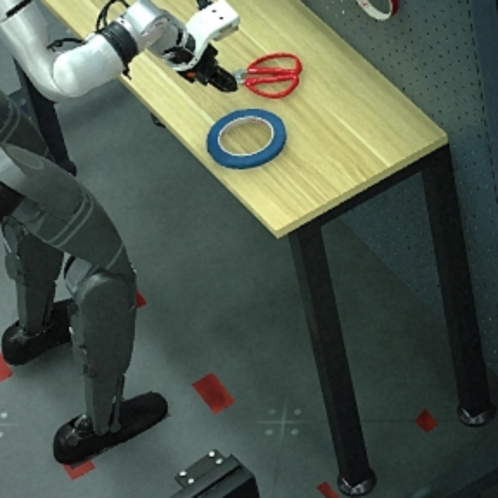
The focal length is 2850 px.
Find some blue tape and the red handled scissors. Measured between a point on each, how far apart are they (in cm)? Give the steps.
Blue tape: at (225, 161), depth ≈ 412.8 cm
Red handled scissors: at (291, 73), depth ≈ 423.5 cm
Difference in the image plane ≈ 17.0 cm
Depth difference = 423.5 − 412.8 = 10.7 cm
Distance = √(difference in the image plane² + depth difference²) = √(17.0² + 10.7²) = 20.1 cm
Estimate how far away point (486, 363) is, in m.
4.426
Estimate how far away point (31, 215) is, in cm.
422.9
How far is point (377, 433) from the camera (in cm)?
454.6
